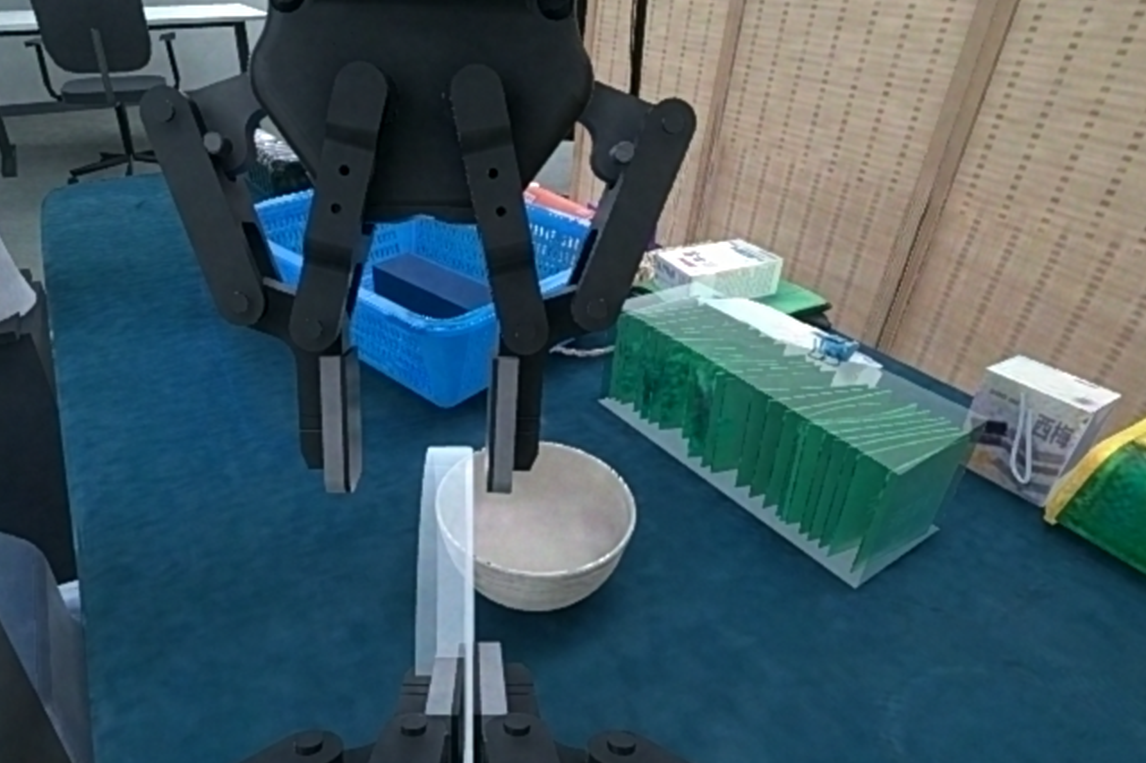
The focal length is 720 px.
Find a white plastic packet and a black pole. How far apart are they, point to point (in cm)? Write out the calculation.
White plastic packet: pixel (751, 316), depth ~ 54.5 cm
Black pole: pixel (636, 25), depth ~ 114.4 cm
Difference across the image ~ 51.5 cm
Depth difference = 114.4 - 54.5 = 59.9 cm
Total distance = sqrt(difference across the image**2 + depth difference**2) = sqrt(51.5**2 + 59.9**2) = 79.0 cm
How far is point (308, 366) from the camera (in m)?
0.19
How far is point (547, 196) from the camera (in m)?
0.94
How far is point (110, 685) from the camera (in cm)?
38.7
